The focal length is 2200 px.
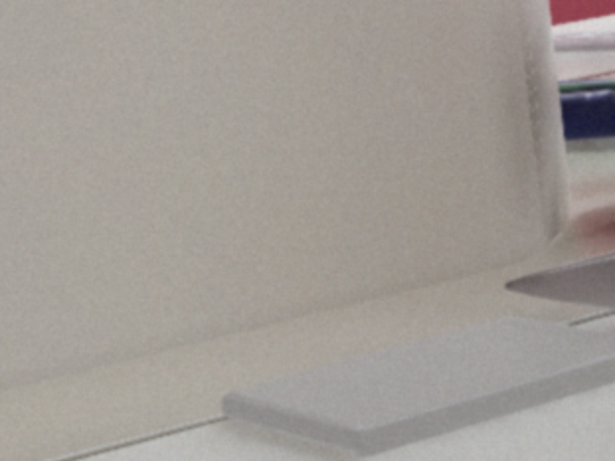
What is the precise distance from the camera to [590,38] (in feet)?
1.564

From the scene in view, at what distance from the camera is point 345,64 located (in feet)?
0.755

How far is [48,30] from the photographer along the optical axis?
21.4 cm

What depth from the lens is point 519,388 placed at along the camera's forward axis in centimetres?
17.8

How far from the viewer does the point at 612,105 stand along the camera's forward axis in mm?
325

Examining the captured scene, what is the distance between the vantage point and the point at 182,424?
0.628 feet

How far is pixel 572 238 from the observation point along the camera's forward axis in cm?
25.4

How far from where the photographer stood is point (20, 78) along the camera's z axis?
8.37 inches
